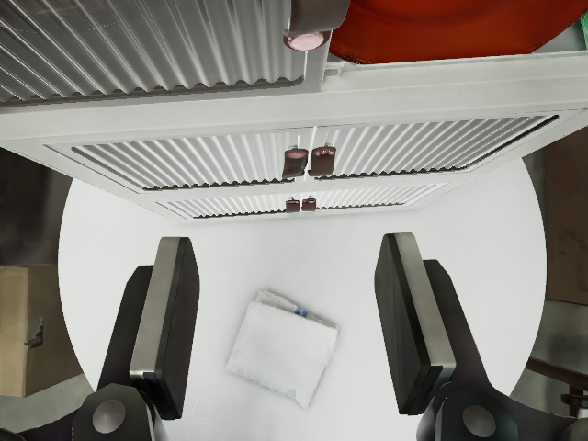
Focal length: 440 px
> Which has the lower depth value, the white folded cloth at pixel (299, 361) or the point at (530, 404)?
The white folded cloth at pixel (299, 361).
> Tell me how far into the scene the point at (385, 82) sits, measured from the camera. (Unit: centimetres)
25.3 centimetres.
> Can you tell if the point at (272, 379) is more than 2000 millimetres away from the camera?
No.
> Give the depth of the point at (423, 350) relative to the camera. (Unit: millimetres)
82 millimetres.
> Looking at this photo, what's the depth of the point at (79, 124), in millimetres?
272 millimetres.
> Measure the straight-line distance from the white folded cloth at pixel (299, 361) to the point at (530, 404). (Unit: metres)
1.149 metres.
